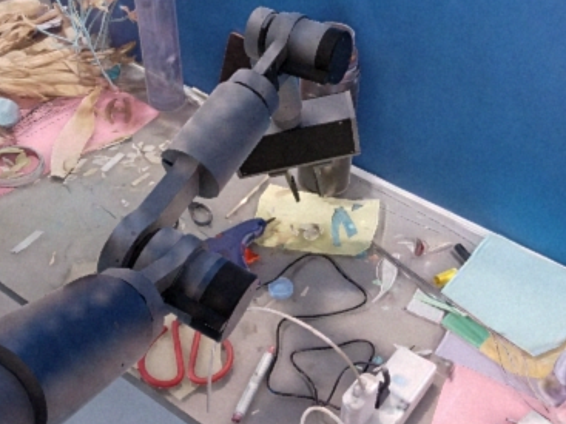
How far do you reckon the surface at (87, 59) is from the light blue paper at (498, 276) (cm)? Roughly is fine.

83

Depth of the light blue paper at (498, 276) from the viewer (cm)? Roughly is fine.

91

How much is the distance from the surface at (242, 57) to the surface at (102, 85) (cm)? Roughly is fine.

28

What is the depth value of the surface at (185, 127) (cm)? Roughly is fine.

60

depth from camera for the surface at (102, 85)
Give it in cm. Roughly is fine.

124

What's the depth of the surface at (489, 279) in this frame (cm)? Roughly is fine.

90

